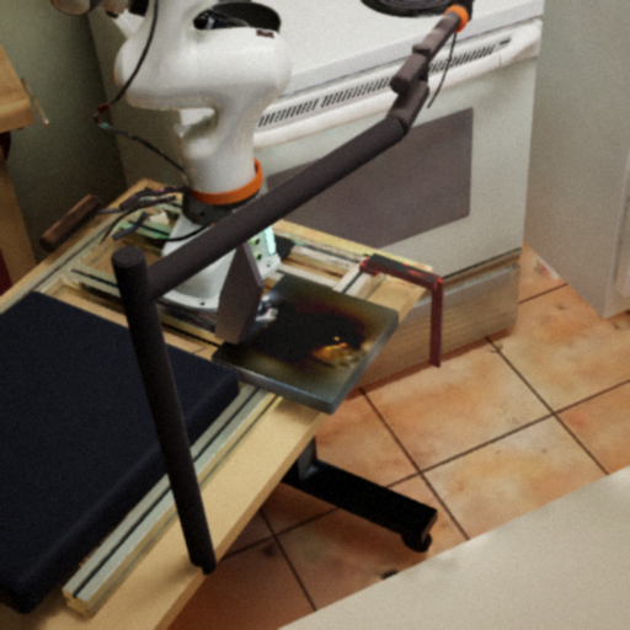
Depth comparison between the dark grey block at pixel (245,281) and the point at (507,30): which is farther?
The point at (507,30) is farther.
Work out how far the flat square dark panel at pixel (292,336) is from the camera's viewpoint. A rough figure will do.
It's roughly 5 ft from the lens.
In terms of depth, which comes first from the camera: the point at (231,92) or the point at (470,62)?
The point at (231,92) is the nearer one.
